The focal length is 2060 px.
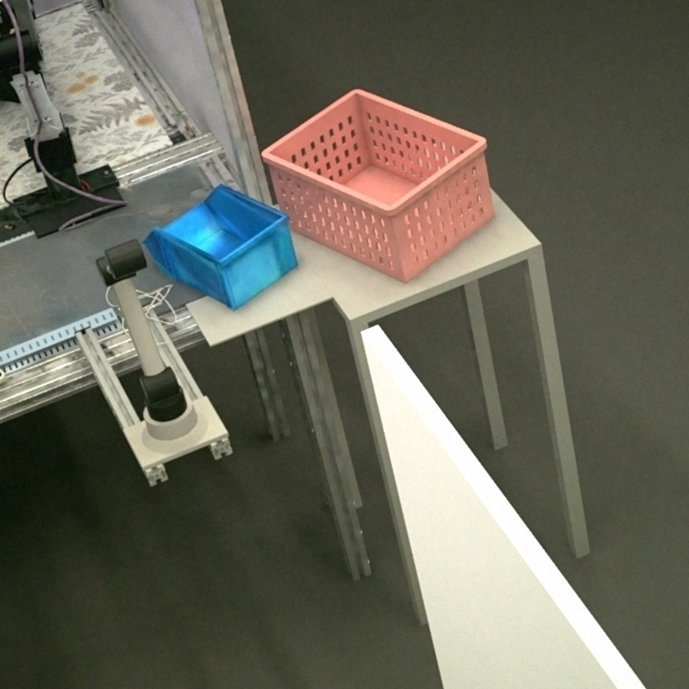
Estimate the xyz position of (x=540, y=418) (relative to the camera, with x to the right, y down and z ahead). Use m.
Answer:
(0.419, 0.159, 4.411)

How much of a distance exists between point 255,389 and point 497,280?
63.2cm

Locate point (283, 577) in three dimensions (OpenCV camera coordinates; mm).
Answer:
(-123, 472, 4182)

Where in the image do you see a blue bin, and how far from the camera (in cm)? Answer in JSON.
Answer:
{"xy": [238, 245], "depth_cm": 377.1}

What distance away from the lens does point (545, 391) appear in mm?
3828

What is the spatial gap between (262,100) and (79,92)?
53.95 inches

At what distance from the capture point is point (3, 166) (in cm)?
415.4

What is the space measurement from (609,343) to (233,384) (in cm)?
85.7

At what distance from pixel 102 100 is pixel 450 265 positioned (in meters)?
1.037

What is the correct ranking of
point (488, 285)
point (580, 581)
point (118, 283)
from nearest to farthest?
point (118, 283) < point (580, 581) < point (488, 285)

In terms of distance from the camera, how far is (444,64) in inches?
221.19

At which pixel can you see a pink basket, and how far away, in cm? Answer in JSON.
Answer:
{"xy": [390, 212], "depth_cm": 348.3}

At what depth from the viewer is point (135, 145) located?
4.122 meters

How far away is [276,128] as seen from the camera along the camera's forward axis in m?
5.524

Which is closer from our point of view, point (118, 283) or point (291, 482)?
point (118, 283)

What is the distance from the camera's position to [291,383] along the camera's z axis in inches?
183.65

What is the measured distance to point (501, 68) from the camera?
5.549m

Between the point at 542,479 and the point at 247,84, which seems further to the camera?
the point at 247,84

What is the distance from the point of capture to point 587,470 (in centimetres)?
426.0
